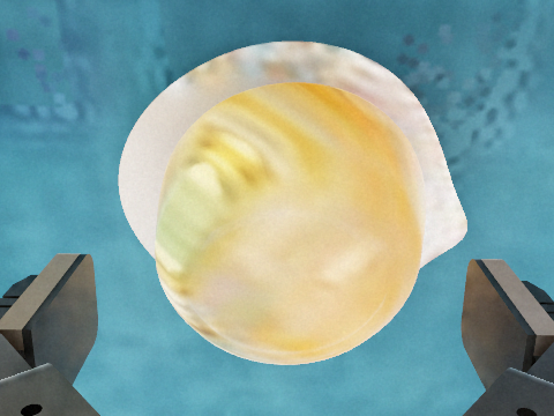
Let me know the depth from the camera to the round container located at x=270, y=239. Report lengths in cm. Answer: Estimated at 14.8cm.
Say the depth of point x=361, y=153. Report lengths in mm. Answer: 152mm.
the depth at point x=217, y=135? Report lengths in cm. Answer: About 15.9cm from the camera.
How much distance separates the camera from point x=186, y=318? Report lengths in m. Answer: About 0.163m.
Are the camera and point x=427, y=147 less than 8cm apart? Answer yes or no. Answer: No
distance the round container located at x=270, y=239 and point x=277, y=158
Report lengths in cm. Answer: Close to 1.8cm.
